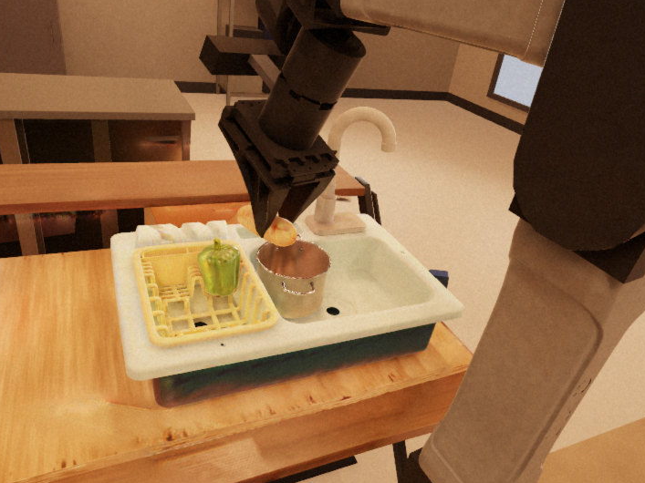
Question: Please tell me whether the faucet spout near column 375, row 116 or the orange brown bread roll near column 277, row 236 is farther from the camera.
Answer: The more distant is the faucet spout.

Question: What's the camera depth reading for the yellow dish rack near column 177, row 266 (cm)? Roughly is fine.
Answer: Maybe 61 centimetres.

Question: Can you see whether the surface at column 618, row 138 or the surface at column 63, row 86 is farther from the camera?
Answer: It's the surface at column 63, row 86.

Question: Say the depth of the surface at column 213, row 379. I need it in cm. Roughly is fine.
Answer: Its depth is about 52 centimetres.

Question: What depth does the camera see the surface at column 543, row 416 at (cm)? Roughly is fine.
Answer: It's roughly 26 centimetres from the lens.

Question: Going by depth from the camera, is the surface at column 629, row 202 the nearer one relative to the surface at column 481, row 27? (Y/N)
Answer: Y.

Question: depth from camera for the surface at column 452, row 440
I need it in cm. Roughly is fine.
Answer: About 31 centimetres.

Question: how far between the surface at column 481, row 27 and the orange brown bread roll near column 277, row 236
I need it in cm. Roughly is fine.
Answer: approx 29 centimetres

